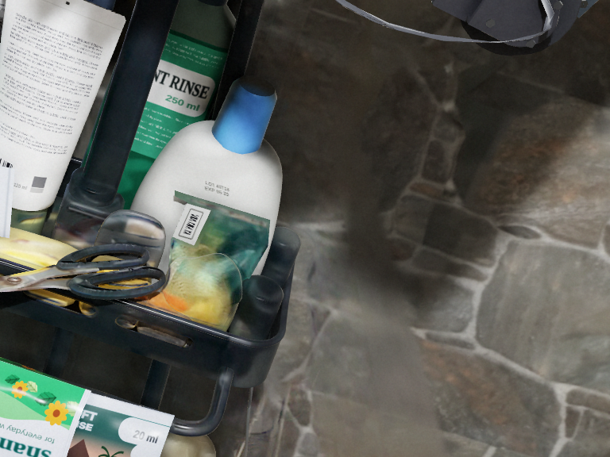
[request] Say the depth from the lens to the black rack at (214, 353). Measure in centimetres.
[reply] The camera is 117.8 centimeters from the black rack at (214, 353).
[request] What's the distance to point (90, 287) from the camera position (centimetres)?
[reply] That's 114.6 centimeters.
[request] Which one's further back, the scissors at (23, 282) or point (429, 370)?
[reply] The farther one is point (429, 370).
